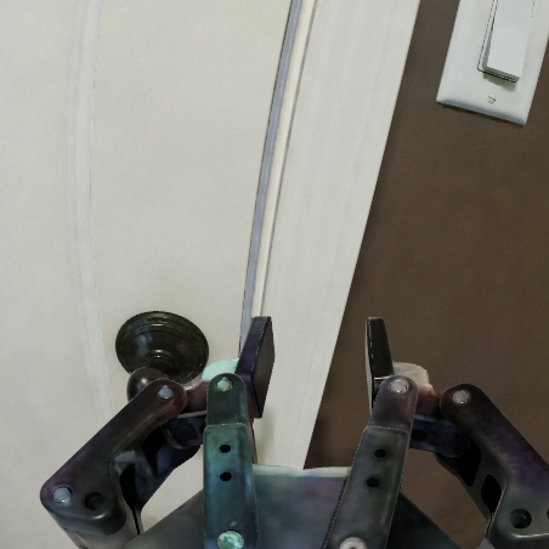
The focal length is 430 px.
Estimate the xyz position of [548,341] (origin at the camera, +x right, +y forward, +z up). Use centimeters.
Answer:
(27.4, 36.8, -7.6)

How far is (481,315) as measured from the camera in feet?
1.083

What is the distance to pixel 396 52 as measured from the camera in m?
0.202

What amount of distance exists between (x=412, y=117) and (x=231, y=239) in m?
0.135

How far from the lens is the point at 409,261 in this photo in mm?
291

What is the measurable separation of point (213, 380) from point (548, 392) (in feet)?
1.498

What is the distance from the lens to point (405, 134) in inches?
9.52

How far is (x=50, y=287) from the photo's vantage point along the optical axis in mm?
279

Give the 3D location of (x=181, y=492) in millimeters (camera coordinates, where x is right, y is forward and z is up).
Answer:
(-104, 407, -229)

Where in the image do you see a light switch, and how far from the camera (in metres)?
(516, 20), 0.199 metres

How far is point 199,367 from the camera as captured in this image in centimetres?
30.7

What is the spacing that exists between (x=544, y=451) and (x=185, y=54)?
65.7cm

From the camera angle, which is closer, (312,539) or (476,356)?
(312,539)

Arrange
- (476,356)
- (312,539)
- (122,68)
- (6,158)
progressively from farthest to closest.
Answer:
(476,356) → (6,158) → (122,68) → (312,539)

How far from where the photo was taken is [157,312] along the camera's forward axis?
0.935ft

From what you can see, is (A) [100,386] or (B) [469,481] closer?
(B) [469,481]

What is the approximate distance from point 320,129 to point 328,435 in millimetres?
281

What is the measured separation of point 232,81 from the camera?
0.216m
